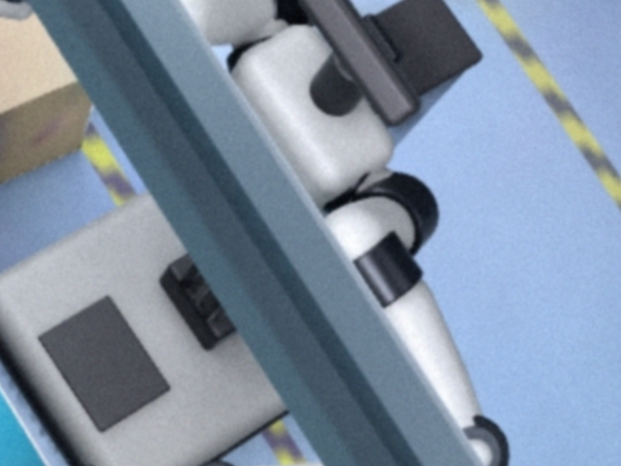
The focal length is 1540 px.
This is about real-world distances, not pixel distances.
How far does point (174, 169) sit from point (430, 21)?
3.168ft

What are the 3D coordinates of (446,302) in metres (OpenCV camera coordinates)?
(0.271, 0.141, 3.113)

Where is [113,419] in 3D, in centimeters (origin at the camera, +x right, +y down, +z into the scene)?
(-33.6, 31.8, 260.2)

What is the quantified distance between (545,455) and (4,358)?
109.5 centimetres

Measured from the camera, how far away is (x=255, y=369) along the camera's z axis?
107.07 inches

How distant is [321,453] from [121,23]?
0.932ft

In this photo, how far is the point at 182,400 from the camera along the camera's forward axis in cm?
265.9

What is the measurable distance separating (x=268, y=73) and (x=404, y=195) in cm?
20.7

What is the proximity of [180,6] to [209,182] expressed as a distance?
0.382 ft

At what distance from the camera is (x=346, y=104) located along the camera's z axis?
5.679 feet

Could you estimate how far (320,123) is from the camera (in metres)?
1.752

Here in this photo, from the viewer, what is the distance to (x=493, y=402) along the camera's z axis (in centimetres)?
307.1

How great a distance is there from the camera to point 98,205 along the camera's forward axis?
9.692 ft

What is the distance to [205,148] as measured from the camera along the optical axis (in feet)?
2.963

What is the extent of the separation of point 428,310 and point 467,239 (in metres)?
1.508

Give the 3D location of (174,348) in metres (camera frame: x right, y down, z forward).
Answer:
(-0.238, 0.203, 2.686)

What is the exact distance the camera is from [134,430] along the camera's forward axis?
2.614 meters

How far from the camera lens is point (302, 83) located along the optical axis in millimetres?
1763
